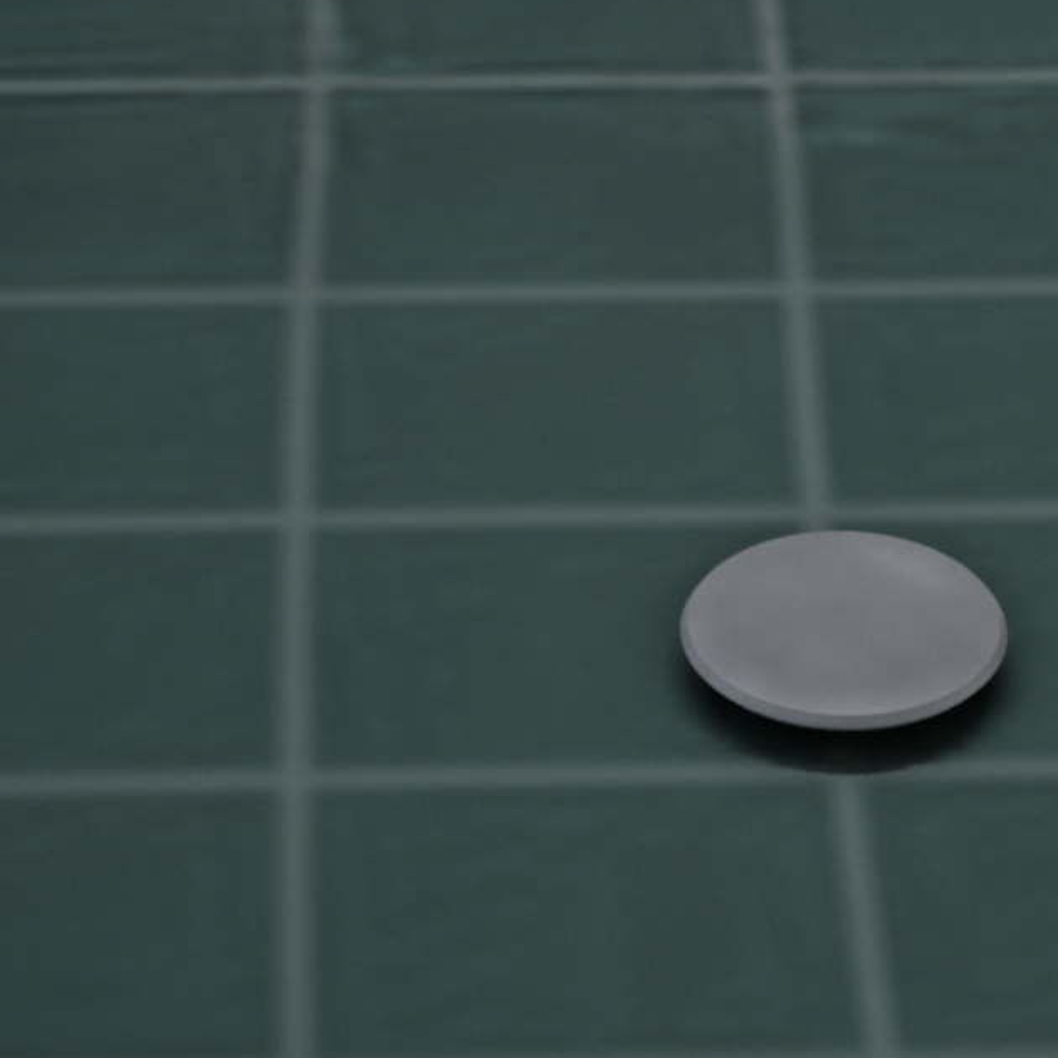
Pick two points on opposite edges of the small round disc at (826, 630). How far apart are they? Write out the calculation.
Actual size ~ 2.9 cm
Endpoints: (680, 630), (1007, 630)
Size in the image = 1007 - 680 = 327 px
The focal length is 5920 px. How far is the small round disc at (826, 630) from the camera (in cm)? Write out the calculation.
Distance = focal length * actual size / size in the image = 5920 * 2.9 / 327 = 52.5 cm
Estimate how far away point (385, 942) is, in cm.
48.9
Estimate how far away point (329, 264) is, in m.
0.574
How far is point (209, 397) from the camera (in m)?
0.555
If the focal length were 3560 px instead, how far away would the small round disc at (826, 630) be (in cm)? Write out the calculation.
Distance = focal length * actual size / size in the image = 3560 * 2.9 / 327 = 31.6 cm
